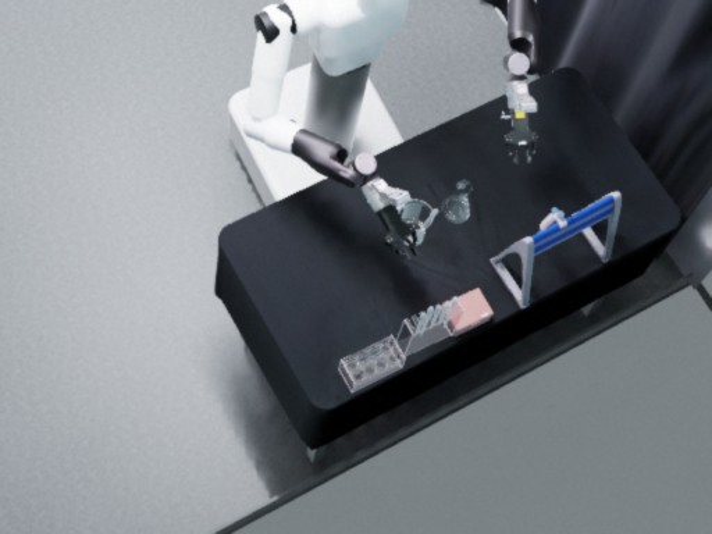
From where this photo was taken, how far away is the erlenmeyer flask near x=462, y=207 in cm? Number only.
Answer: 360
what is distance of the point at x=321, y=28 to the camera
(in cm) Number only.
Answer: 333
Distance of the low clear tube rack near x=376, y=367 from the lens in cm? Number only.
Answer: 340
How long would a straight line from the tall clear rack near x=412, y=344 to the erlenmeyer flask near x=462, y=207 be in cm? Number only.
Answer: 41
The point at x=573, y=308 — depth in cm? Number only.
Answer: 390
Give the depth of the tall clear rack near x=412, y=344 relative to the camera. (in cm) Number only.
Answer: 349
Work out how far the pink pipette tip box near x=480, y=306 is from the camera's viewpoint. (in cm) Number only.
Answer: 351
